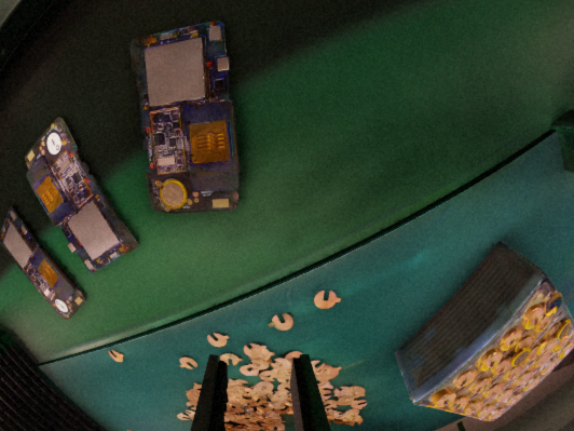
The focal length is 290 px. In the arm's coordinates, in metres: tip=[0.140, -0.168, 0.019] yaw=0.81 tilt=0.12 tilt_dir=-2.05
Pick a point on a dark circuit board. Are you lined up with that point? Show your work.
Dark circuit board: at (55, 176)
Spot straight below the gripper: (273, 259)
Offset right in the image ≈ -0.184 m
Offset up in the image ≈ 0.065 m
Image right, in the arm's axes = (cos(yaw), sin(yaw)) = (cos(0.81), sin(0.81)) = (0.689, 0.724)
Image up, in the arm's axes = (-sin(yaw), cos(yaw)) = (-0.724, 0.689)
Move = offset right * image right + offset up * image up = -0.184 * (0.689, 0.724) + 0.065 * (-0.724, 0.689) = (-0.174, -0.088) m
Target = tip + move = (0.140, -0.168) + (-0.174, -0.088) = (-0.034, -0.256) m
Distance to move = sqrt((-0.174)^2 + (-0.088)^2) = 0.195 m
Lined up (within 0.02 m)? 0.195 >= 0.02, so no
